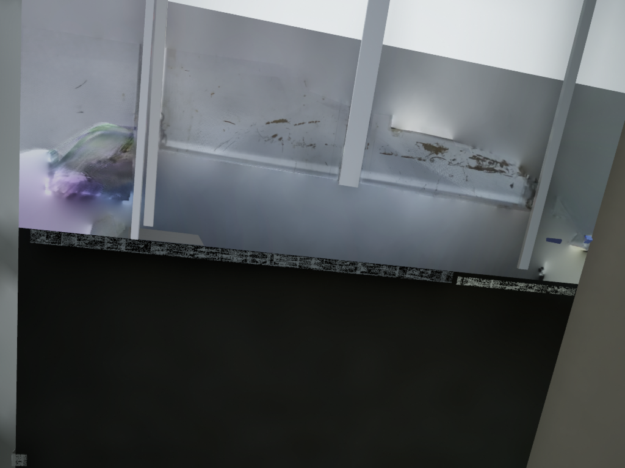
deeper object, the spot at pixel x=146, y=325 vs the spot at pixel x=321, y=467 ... spot at pixel x=321, y=467
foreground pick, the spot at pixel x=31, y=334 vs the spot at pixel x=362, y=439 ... spot at pixel x=31, y=334
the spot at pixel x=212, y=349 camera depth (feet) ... 3.9
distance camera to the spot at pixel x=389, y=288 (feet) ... 4.1
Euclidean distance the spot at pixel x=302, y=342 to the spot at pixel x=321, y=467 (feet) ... 1.4
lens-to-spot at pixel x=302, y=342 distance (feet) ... 4.0
